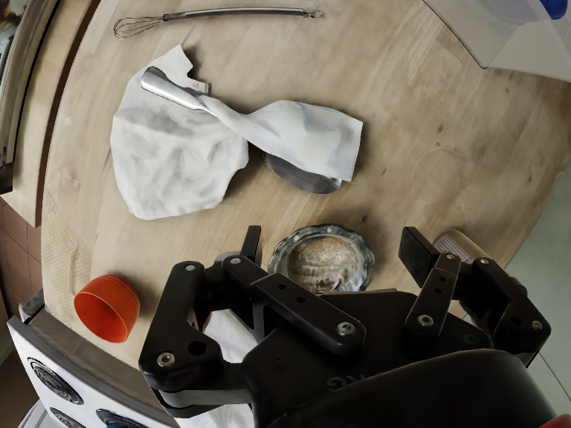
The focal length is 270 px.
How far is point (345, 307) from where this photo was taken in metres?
0.087

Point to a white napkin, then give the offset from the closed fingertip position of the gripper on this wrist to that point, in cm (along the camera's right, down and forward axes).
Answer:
(192,157), offset (-10.5, -5.8, 4.0)

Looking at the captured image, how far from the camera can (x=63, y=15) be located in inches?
7.48

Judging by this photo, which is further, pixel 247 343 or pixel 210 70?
pixel 247 343

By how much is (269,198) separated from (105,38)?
219 mm

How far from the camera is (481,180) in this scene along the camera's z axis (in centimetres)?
21.3

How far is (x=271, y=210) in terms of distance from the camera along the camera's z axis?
0.750 ft

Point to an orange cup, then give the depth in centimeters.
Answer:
(104, 307), 26.8 centimeters

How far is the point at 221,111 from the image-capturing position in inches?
7.08

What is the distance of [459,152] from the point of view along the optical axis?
0.205 m

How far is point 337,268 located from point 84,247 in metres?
0.282

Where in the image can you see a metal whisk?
[189, 15]

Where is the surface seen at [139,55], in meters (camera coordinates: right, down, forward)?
(-0.125, -0.136, 0.179)

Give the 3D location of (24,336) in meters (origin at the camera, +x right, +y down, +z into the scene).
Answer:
(-0.586, 0.274, 0.351)

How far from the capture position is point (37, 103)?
9.11 inches

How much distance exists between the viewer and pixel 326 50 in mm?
180

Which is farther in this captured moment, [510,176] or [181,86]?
[510,176]

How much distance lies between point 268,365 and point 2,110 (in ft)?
1.398

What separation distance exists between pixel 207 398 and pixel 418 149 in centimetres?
22.6
